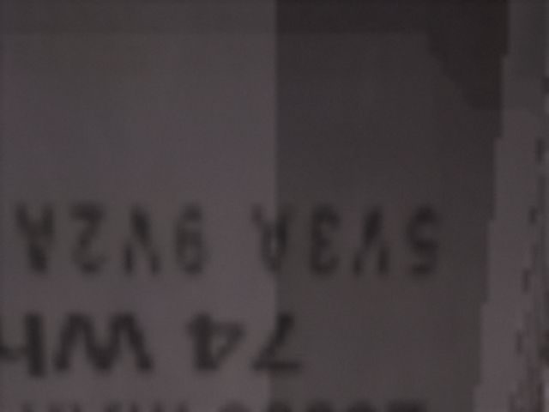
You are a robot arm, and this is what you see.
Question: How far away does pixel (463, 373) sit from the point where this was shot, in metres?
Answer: approximately 0.065 metres

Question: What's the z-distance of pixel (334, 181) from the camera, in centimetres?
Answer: approximately 6.0 centimetres

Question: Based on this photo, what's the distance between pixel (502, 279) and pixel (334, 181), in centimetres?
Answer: approximately 1.9 centimetres

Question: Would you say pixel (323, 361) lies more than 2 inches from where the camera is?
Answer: yes

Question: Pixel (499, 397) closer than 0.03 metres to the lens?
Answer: no

